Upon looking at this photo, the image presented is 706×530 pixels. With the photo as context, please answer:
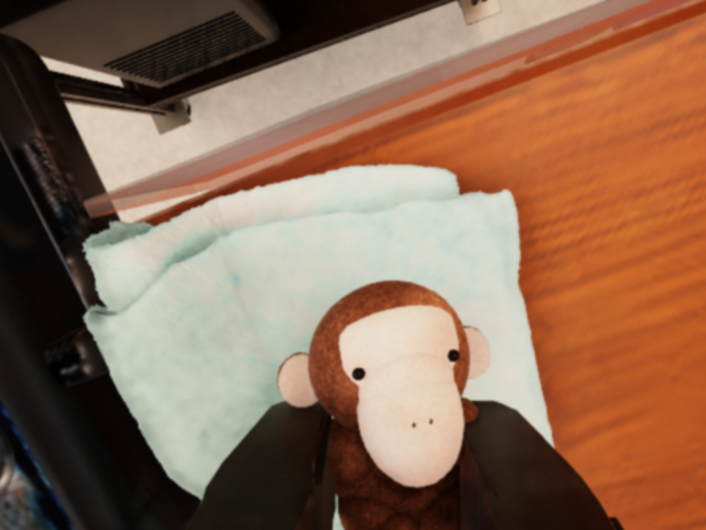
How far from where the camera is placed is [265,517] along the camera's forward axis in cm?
8.2

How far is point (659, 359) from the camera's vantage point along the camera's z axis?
160mm

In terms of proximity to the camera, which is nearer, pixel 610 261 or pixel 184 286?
pixel 184 286

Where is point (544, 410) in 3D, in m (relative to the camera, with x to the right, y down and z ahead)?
(0.056, 0.042, 0.154)

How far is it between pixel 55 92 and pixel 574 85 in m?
0.131

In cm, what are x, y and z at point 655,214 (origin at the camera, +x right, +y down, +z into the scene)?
(8.7, -1.4, 15.1)

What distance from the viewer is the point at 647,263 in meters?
0.154

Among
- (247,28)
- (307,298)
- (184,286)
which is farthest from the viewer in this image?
(247,28)

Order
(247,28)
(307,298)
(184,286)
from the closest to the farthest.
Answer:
(184,286) < (307,298) < (247,28)

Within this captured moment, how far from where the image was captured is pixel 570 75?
0.477 feet

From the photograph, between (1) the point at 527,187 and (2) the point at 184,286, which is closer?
(2) the point at 184,286

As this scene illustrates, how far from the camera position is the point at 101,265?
12.4 centimetres

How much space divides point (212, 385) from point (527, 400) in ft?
0.286

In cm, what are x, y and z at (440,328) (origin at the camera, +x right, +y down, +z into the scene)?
(1.7, 1.2, 10.4)

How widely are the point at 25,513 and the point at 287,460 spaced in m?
0.081

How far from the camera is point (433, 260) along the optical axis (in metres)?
0.149

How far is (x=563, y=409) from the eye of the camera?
0.165m

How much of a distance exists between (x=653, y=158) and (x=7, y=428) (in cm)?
17.7

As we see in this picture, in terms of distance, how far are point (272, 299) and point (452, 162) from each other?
0.205ft

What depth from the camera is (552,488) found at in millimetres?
89

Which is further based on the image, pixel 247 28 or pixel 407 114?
pixel 247 28

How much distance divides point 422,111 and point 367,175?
0.078 ft

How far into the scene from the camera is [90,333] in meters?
0.134
